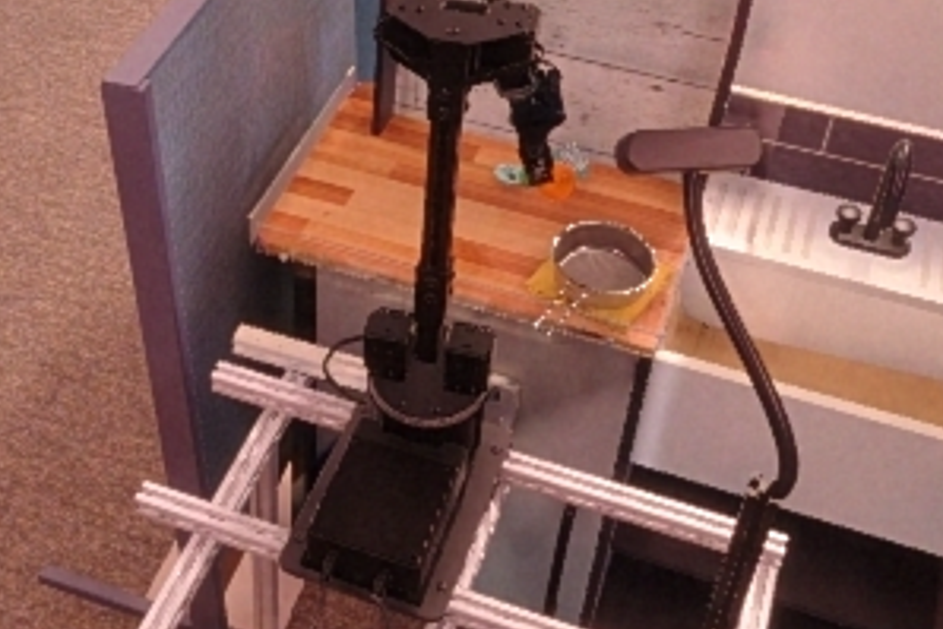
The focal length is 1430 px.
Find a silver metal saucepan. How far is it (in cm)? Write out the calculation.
Location: (612, 257)
Edge pixels: (553, 265), (658, 265)
Apparent span = 658 − 553 = 105 px
True span ≈ 9.4 cm
Depth = focal length × true span ÷ apparent span = 1430 × 9.4 ÷ 105 = 128.0 cm
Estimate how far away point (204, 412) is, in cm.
143.1
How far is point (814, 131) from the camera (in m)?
1.393
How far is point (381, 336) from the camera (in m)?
1.084
